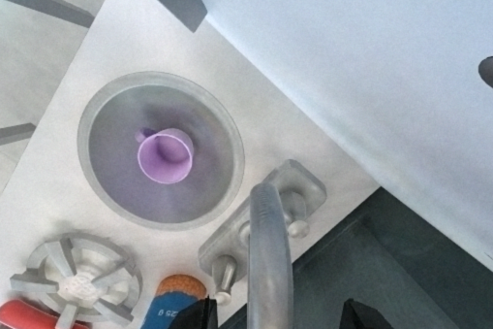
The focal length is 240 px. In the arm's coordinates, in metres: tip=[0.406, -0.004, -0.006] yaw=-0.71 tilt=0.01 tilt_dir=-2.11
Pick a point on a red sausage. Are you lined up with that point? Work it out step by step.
Red sausage: pixel (32, 322)
Going straight down, the gripper lands at: (272, 281)
Offset right in the image ~ -0.271 m
Offset up in the image ~ -0.182 m
Image right, in the arm's axes = (cos(yaw), sin(yaw)) = (cos(-0.71), sin(-0.71)) = (0.758, -0.652)
Image up, in the arm's axes = (-sin(yaw), cos(yaw)) = (0.652, 0.758)
Move = offset right * image right + offset up * image up = -0.271 * (0.758, -0.652) + (-0.182) * (0.652, 0.758) = (-0.324, 0.039) m
New position = tip + move = (0.406, -0.004) + (-0.324, 0.039) = (0.082, 0.035) m
Distance to move = sqrt((-0.324)**2 + 0.039**2) = 0.326 m
Lined up (within 0.02 m)? 0.326 >= 0.02, so no
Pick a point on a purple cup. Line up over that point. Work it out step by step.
Purple cup: pixel (161, 165)
Going straight down, the gripper lands at: (272, 281)
Offset right in the image ~ -0.110 m
Offset up in the image ~ 0.000 m
Image right, in the arm's axes = (cos(yaw), sin(yaw)) = (cos(-0.71), sin(-0.71)) = (0.758, -0.652)
Image up, in the arm's axes = (-sin(yaw), cos(yaw)) = (0.652, 0.758)
Move = offset right * image right + offset up * image up = -0.110 * (0.758, -0.652) + 0.000 * (0.652, 0.758) = (-0.083, 0.072) m
New position = tip + move = (0.406, -0.004) + (-0.083, 0.072) = (0.323, 0.068) m
Distance to move = sqrt((-0.083)**2 + 0.072**2) = 0.110 m
Lined up before the move (within 0.02 m)? 0.110 >= 0.02, so no
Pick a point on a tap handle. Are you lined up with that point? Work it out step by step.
Tap handle: pixel (222, 282)
Going straight down, the gripper lands at: (272, 281)
Offset right in the image ~ -0.034 m
Offset up in the image ~ -0.085 m
Image right, in the arm's axes = (cos(yaw), sin(yaw)) = (cos(-0.71), sin(-0.71)) = (0.758, -0.652)
Image up, in the arm's axes = (-sin(yaw), cos(yaw)) = (0.652, 0.758)
Move = offset right * image right + offset up * image up = -0.034 * (0.758, -0.652) + (-0.085) * (0.652, 0.758) = (-0.081, -0.042) m
New position = tip + move = (0.406, -0.004) + (-0.081, -0.042) = (0.325, -0.046) m
Distance to move = sqrt((-0.081)**2 + (-0.042)**2) = 0.091 m
Lined up (within 0.02 m)? 0.091 >= 0.02, so no
